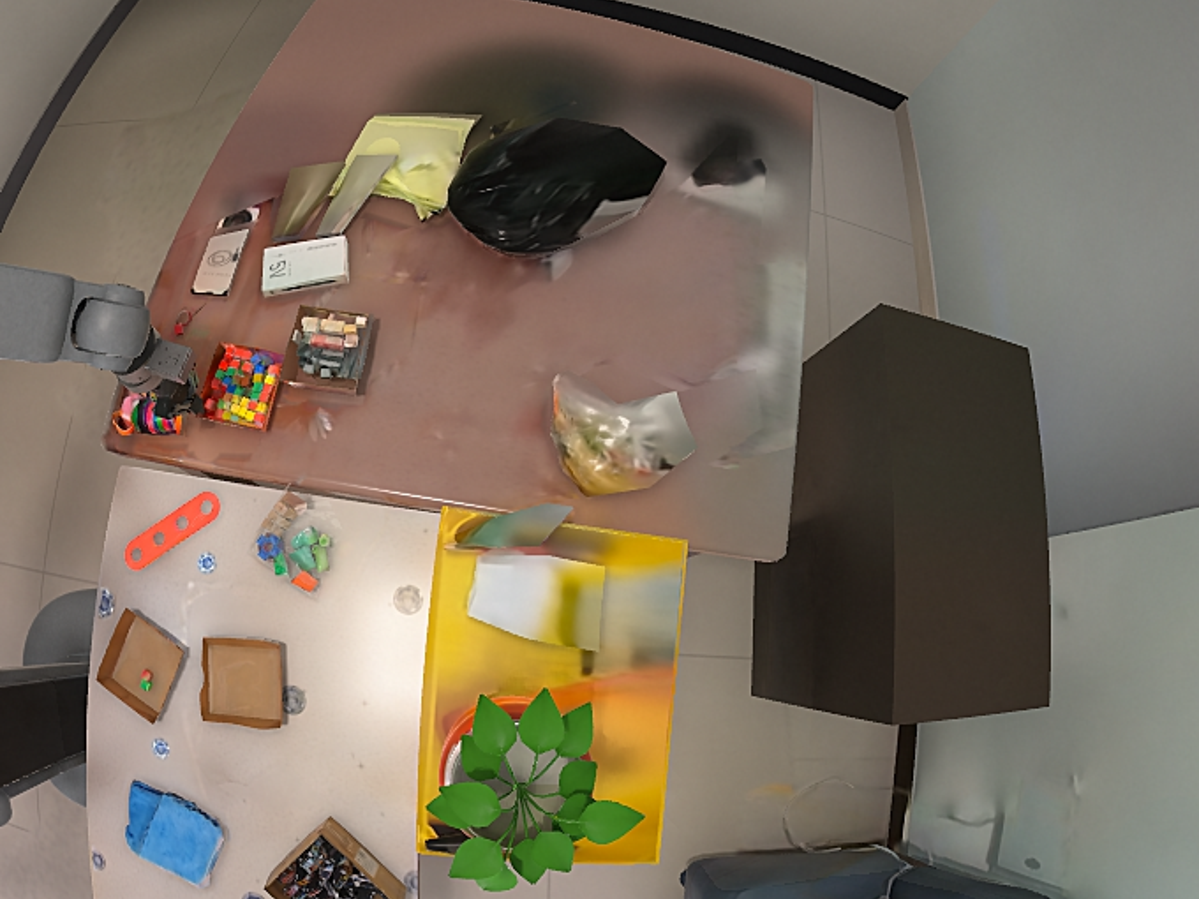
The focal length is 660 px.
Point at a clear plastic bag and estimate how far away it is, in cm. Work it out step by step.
Location: (639, 439)
Endpoints: (551, 431), (694, 441)
Apparent span = √((694 − 551)² + (441 − 431)²) = 143 px
Actual span ≈ 23.2 cm
Depth = focal length × actual span / apparent span = 660 × 23.2 / 143 = 107.1 cm
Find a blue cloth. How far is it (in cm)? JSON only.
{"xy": [196, 846], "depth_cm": 75.4}
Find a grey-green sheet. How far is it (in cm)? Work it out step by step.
Location: (505, 531)
Endpoints: (469, 544), (564, 518)
Apparent span = √((564 − 469)² + (544 − 518)²) = 98 px
Actual span ≈ 13.2 cm
Depth = focal length × actual span / apparent span = 660 × 13.2 / 98 = 88.9 cm
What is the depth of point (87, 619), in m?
1.112
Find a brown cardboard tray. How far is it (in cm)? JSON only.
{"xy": [164, 656], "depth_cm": 81.1}
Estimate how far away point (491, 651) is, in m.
0.833
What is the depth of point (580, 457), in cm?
103.4
